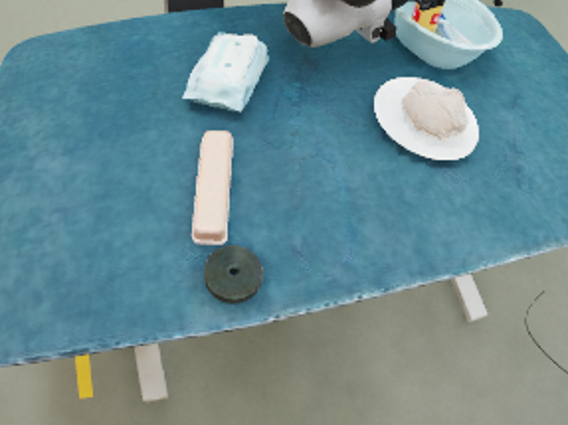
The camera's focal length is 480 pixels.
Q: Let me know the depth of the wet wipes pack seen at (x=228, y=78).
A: 76.9 centimeters
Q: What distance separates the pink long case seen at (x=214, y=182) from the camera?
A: 70.1 centimeters
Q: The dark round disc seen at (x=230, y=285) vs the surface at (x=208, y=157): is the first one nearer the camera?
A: Yes
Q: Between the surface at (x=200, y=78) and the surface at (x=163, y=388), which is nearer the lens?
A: The surface at (x=200, y=78)
